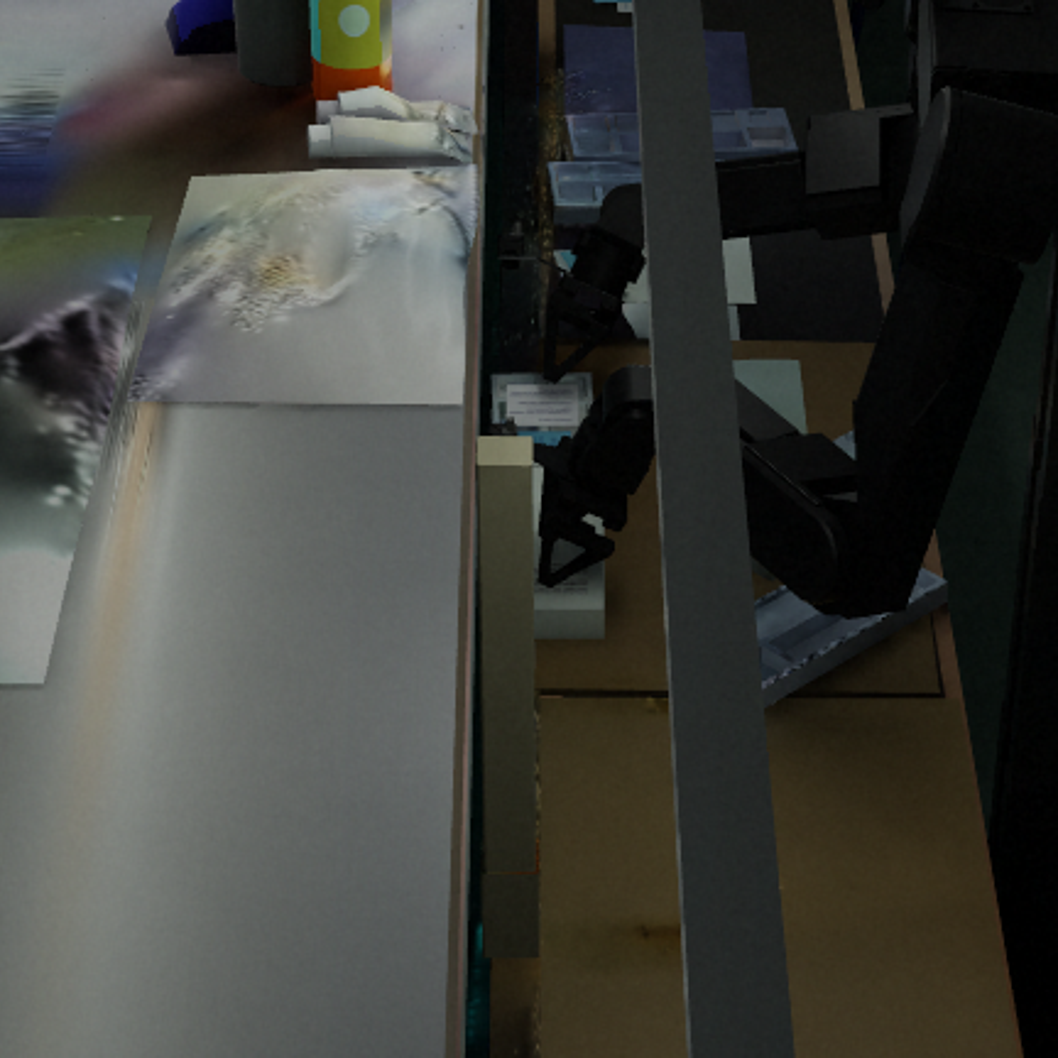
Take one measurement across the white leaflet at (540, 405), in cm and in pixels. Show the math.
Real span ≈ 6.9 cm
Edge pixels: (506, 405), (577, 405)
Span in pixels = 577 − 506 = 71 px
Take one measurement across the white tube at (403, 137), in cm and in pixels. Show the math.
Real span ≈ 13.4 cm
Edge pixels: (309, 136), (465, 139)
Span in pixels = √((465 − 309)² + (139 − 136)²) = 156 px
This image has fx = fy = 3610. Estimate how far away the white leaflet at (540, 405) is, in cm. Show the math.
Distance from the camera = focal length × real span ÷ span in pixels = 3610 × 6.9 ÷ 71 = 350.8 cm
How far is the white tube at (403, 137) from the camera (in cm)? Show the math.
Distance from the camera = focal length × real span ÷ span in pixels = 3610 × 13.4 ÷ 156 = 310.1 cm
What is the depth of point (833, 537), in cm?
296.5
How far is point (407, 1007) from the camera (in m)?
2.097
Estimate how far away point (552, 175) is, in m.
3.940
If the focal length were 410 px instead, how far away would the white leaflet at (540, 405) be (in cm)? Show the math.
Distance from the camera = focal length × real span ÷ span in pixels = 410 × 6.9 ÷ 71 = 39.8 cm
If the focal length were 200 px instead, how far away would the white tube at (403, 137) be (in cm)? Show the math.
Distance from the camera = focal length × real span ÷ span in pixels = 200 × 13.4 ÷ 156 = 17.2 cm
